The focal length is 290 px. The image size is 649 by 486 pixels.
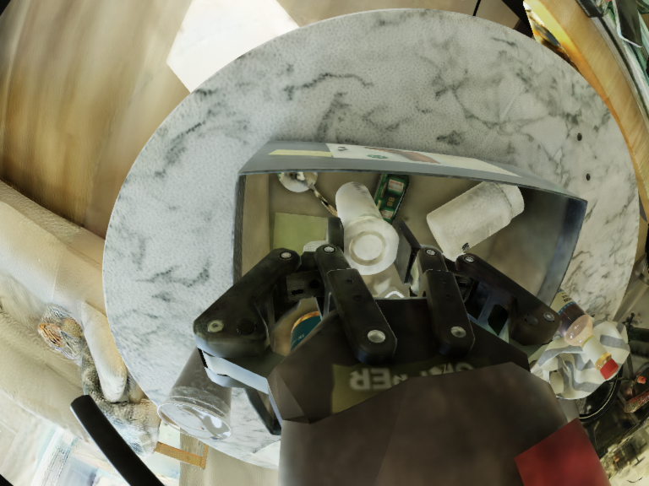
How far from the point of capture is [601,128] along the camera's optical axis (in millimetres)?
244

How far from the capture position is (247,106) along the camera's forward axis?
0.240 meters

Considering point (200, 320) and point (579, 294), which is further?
point (579, 294)

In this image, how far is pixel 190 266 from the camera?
1.031 feet

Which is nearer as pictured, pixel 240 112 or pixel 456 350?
pixel 456 350

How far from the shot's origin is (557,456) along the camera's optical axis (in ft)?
0.080

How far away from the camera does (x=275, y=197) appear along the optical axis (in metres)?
0.279

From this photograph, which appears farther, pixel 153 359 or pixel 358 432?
pixel 153 359

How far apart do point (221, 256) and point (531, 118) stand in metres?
0.381

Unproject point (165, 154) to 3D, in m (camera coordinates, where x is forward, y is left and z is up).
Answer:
(0.254, 0.160, 0.089)

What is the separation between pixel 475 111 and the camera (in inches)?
9.67

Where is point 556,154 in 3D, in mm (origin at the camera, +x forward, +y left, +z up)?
(264, -282, 107)

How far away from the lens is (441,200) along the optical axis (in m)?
0.286

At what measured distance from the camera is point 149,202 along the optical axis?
0.276 metres

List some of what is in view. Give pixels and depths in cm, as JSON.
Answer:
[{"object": "white pill bottle", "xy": [466, 229], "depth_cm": 24.7}, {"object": "white capped container", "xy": [361, 203], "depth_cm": 17.9}, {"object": "cup", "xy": [198, 396], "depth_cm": 27.3}]

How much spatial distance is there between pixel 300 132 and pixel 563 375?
0.647 meters

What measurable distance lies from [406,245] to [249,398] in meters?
0.222

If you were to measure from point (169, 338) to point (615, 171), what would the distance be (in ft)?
2.345
